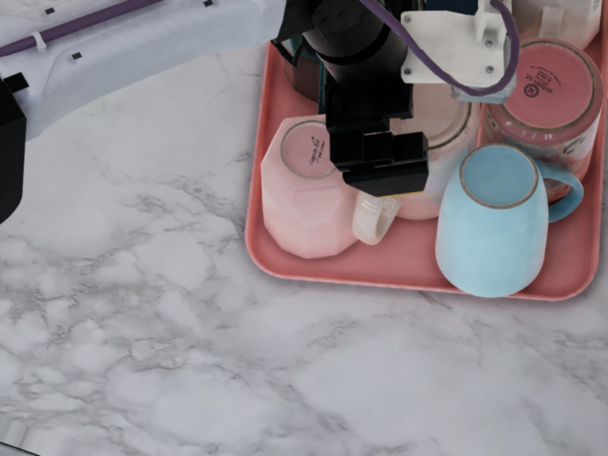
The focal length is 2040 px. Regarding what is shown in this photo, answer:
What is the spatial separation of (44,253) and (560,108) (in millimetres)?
412

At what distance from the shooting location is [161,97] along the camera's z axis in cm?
161.5

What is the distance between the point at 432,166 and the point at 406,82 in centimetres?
11.1

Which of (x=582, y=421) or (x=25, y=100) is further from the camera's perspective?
(x=582, y=421)

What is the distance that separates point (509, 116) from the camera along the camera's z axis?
1464mm

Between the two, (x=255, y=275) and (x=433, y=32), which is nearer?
(x=433, y=32)

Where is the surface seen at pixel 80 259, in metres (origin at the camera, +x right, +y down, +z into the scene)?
(-0.172, 0.024, 1.566)

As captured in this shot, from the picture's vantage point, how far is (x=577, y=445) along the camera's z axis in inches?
59.01

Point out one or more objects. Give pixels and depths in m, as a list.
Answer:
- light blue mug (469, 249): 1.478 m

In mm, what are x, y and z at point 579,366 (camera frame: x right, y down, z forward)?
(206, 104, 1521)

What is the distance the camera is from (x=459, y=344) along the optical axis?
153.1 cm

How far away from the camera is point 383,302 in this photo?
1.545 meters

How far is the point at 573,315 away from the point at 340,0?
0.406 m

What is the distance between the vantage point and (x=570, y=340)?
152.9cm

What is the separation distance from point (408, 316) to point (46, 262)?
0.921ft

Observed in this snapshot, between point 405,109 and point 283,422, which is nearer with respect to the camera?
point 405,109

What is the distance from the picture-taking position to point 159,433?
4.963 feet

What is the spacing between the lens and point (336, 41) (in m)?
1.314
